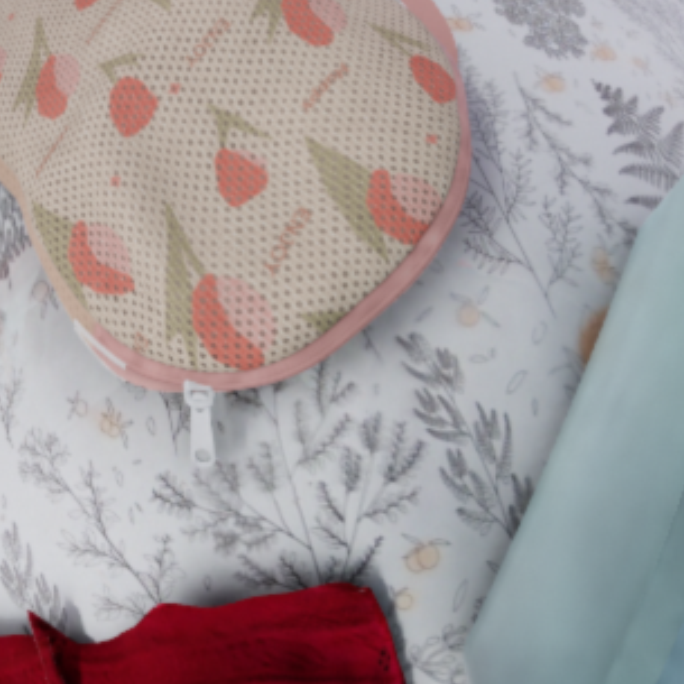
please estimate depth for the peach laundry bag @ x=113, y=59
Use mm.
Around 154 mm
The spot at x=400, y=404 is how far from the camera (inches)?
Around 7.8 in
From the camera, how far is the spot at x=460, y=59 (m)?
Around 0.236 m
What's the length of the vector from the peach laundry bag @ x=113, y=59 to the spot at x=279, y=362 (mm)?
Around 124 mm
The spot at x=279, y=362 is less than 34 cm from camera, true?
Yes
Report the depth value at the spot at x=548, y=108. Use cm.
Around 23.6 cm
